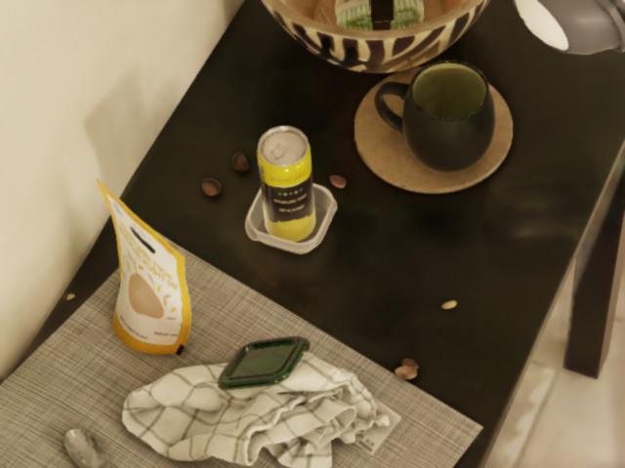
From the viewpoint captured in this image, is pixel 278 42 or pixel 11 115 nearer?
pixel 11 115

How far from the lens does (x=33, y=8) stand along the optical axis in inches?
74.01

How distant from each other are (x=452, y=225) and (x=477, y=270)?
0.07 m

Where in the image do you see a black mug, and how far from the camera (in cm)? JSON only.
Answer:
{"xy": [454, 94], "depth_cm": 223.1}

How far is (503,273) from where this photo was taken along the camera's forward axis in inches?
84.66

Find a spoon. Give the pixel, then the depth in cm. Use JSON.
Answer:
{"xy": [80, 439], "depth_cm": 203.8}

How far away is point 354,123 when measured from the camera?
7.447ft

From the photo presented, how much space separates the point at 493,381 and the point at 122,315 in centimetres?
40.4

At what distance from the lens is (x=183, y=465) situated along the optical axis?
2.03 meters

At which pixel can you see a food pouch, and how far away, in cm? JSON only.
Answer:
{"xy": [165, 327], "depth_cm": 207.4}

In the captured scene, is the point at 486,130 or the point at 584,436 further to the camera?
the point at 584,436

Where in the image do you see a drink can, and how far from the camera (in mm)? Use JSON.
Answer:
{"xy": [292, 208], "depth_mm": 2125}

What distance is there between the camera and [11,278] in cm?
203.7

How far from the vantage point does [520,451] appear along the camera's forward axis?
286.0cm

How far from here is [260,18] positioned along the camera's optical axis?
238.3 centimetres

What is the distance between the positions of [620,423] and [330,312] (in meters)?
0.89

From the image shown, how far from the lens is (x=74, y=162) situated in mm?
2089

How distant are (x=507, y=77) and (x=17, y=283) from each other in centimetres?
64.3

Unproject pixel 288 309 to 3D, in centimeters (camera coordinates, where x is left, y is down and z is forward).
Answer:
(2.6, 8.3, 213.5)

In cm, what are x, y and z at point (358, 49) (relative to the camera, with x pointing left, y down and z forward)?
(-5.2, -20.6, 218.0)

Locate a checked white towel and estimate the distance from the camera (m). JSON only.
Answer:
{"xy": [332, 409], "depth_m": 2.004}
